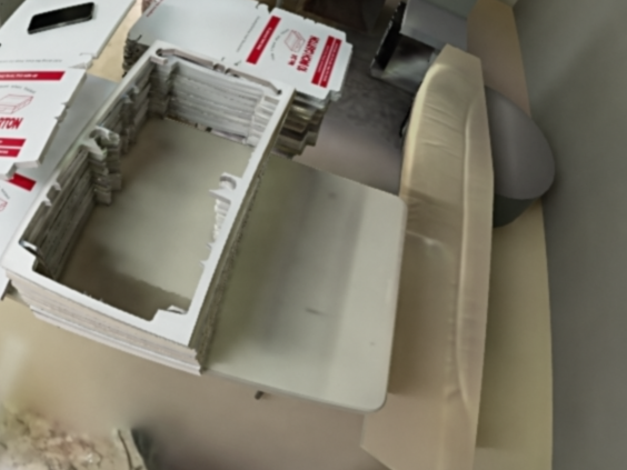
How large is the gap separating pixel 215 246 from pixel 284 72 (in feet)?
1.88

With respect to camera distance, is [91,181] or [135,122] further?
[135,122]

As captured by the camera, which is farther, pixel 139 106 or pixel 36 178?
pixel 139 106

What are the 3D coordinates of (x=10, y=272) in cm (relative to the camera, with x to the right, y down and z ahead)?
(-54.9, 7.1, 68.4)

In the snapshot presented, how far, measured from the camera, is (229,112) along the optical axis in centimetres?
112.4

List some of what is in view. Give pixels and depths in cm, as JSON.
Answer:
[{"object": "white printed box blank", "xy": [37, 80], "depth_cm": 76.7}]

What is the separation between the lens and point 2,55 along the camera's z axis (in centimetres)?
80.4

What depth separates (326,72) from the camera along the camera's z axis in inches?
46.43

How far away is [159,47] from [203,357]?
0.72 m

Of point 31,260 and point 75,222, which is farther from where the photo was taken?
point 75,222

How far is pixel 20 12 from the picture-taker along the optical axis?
2.935ft

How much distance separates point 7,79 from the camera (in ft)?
2.51

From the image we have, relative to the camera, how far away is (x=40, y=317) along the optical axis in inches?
32.34

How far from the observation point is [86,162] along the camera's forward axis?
2.869 feet

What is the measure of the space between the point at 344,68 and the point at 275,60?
20.1 cm

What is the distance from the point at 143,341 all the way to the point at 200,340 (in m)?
0.10

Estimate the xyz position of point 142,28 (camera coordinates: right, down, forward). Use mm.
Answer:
(-493, -552, 1093)

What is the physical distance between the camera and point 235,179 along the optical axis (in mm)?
865
